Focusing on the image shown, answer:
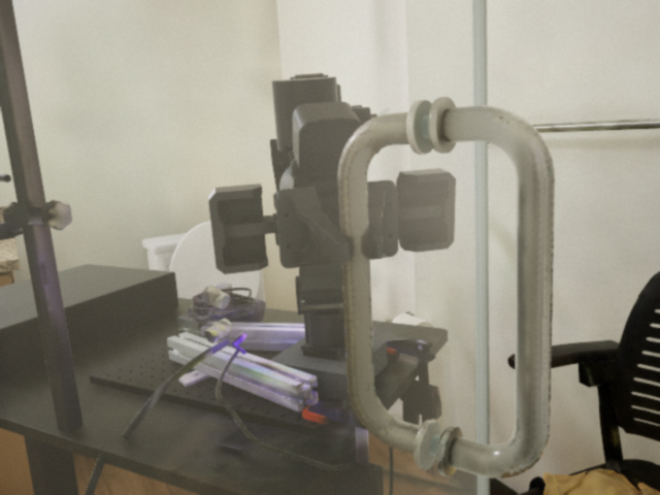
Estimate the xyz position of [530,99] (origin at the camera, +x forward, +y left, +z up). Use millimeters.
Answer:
(1326, -478, 353)

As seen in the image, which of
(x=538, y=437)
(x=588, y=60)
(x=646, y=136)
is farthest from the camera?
(x=588, y=60)

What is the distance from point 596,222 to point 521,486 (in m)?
0.796

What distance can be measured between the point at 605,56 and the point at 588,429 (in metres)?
0.852

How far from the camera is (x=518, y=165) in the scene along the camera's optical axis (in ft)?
0.941

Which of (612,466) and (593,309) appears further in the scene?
(593,309)

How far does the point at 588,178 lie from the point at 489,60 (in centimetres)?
41.0

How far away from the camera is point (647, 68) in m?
1.081

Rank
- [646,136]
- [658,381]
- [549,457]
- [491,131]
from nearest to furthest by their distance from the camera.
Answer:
[491,131] → [658,381] → [646,136] → [549,457]

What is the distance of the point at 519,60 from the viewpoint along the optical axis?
4.384 ft

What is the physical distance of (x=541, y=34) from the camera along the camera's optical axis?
1271mm

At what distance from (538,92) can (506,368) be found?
2.408ft

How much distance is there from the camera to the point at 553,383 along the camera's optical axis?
1.400 meters

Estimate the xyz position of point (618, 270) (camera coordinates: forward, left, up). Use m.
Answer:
(1.200, -0.622, -0.050)

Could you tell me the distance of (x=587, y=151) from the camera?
121.9 cm

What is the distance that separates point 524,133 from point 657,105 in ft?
3.217

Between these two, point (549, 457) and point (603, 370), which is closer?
point (603, 370)

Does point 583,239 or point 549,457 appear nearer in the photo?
point 583,239

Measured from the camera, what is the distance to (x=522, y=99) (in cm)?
134.6

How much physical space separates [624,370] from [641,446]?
34.4 centimetres

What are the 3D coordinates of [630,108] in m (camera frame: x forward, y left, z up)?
(1.122, -0.607, 0.280)

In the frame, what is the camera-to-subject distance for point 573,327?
52.00 inches

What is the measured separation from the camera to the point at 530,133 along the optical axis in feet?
0.927
